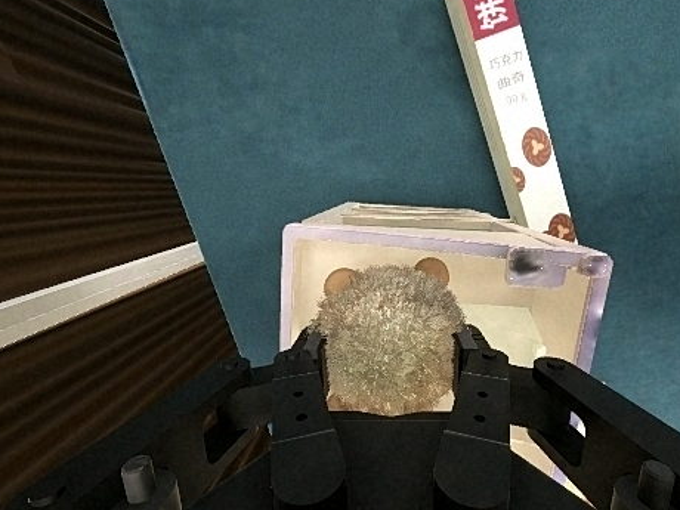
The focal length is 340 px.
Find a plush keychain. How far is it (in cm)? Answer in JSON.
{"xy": [379, 324], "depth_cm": 12.2}
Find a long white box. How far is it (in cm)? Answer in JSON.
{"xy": [524, 185], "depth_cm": 31.9}
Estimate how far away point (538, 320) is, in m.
0.18
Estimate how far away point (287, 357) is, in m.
0.11
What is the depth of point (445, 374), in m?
0.13
